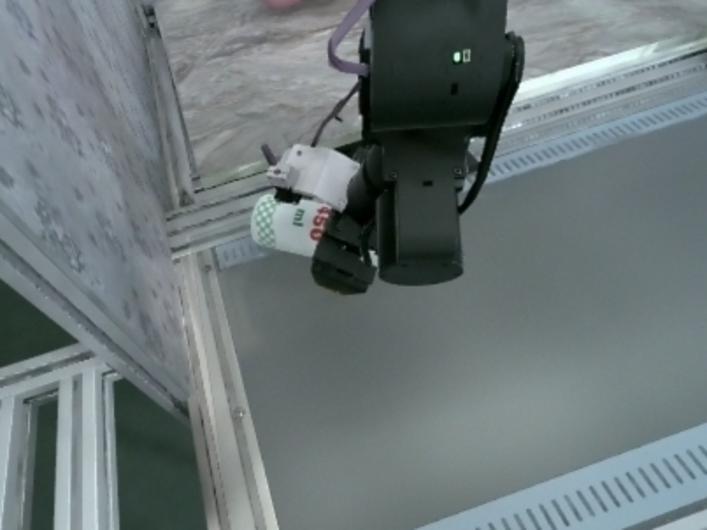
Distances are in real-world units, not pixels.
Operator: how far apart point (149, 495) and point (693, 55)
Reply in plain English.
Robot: It comes to 143.4 cm.
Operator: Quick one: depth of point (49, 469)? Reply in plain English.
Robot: Looks like 103.0 cm.
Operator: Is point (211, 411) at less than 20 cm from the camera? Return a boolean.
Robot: false
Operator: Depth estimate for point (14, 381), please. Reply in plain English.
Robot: Looks like 29.7 cm.
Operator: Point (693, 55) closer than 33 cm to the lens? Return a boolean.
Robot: false
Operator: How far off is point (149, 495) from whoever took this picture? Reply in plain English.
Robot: About 100.1 cm.
